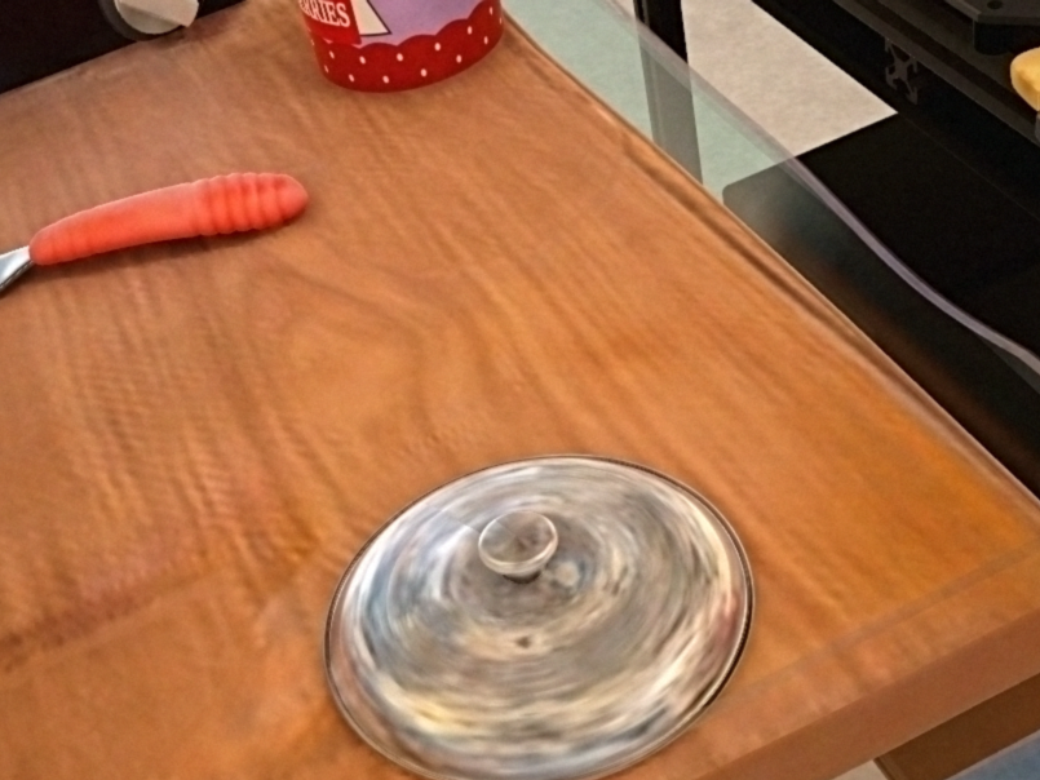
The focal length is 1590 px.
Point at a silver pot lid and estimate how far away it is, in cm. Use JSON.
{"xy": [441, 634], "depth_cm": 32.4}
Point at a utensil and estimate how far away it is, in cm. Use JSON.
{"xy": [150, 208], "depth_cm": 46.3}
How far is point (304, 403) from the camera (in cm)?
40.8
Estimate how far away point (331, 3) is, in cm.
50.2
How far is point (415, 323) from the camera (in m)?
0.425
